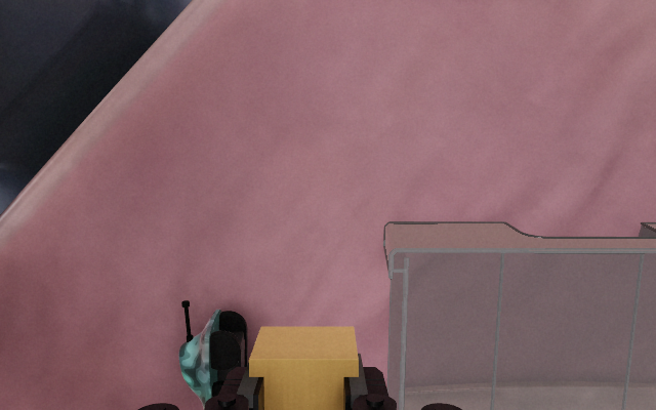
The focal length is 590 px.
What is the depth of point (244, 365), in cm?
33.4
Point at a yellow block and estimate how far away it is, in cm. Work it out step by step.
Position in the image: (327, 353)
Edge pixels: (249, 367), (358, 367)
Size in the image = 358 - 249 = 109 px
Physical size ≈ 3.4 cm
Depth = focal length × physical size / size in the image = 590 × 3.4 / 109 = 18.4 cm
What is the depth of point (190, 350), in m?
0.308
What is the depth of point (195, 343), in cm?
30.9
